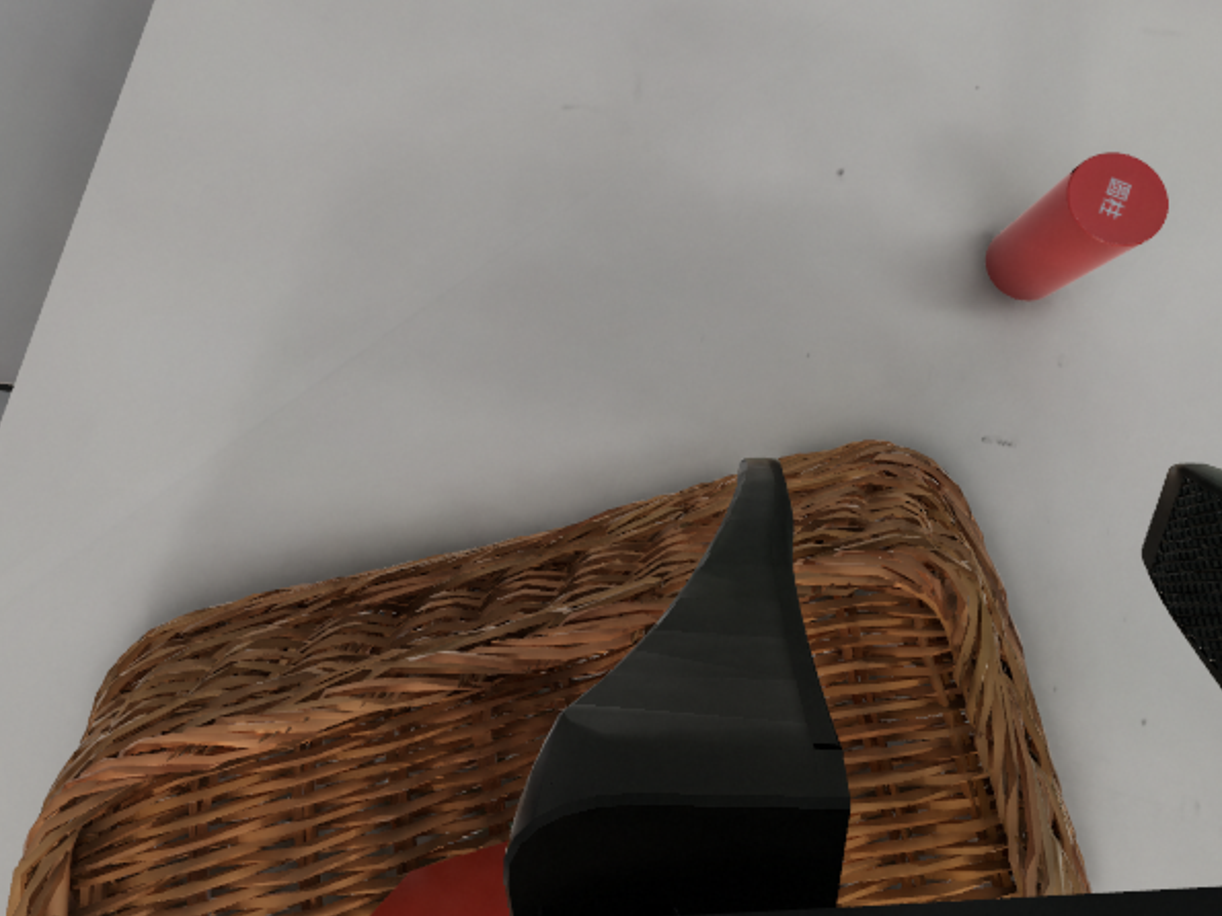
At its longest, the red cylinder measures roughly 0.064 meters.
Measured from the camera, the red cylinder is 0.217 meters away.
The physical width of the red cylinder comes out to 0.030 meters.
